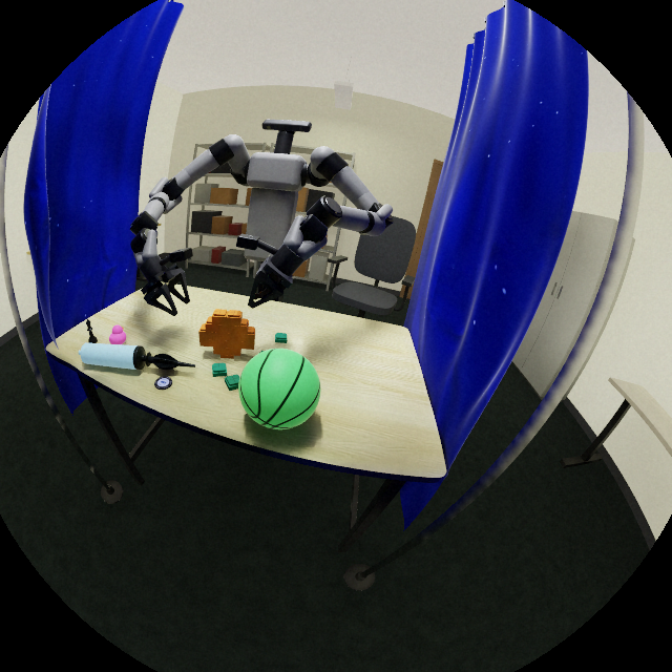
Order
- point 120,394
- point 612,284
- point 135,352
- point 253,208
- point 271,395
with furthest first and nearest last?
1. point 253,208
2. point 135,352
3. point 120,394
4. point 271,395
5. point 612,284

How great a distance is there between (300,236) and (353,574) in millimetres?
1119

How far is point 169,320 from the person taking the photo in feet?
2.149

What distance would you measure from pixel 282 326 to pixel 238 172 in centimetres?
60.9

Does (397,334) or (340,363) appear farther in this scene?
(397,334)

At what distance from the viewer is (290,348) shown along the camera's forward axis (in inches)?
26.07

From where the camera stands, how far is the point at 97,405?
0.565 m

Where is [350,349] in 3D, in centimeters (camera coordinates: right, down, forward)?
(3.9, 3.6, 71.5)

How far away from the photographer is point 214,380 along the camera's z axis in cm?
49.6

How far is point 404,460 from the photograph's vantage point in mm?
412

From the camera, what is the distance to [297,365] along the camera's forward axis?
0.387m

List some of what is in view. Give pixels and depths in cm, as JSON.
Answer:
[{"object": "green ball", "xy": [285, 397], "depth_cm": 35.8}, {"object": "light blue hand pump", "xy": [114, 352], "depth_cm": 41.6}]

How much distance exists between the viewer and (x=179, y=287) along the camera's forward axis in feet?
2.861

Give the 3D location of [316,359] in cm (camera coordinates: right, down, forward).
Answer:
(-4.8, 5.8, 64.0)

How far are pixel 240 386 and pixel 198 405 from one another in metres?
0.127

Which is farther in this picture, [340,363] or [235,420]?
[340,363]

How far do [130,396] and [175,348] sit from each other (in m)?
0.188

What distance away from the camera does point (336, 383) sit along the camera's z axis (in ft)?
1.874
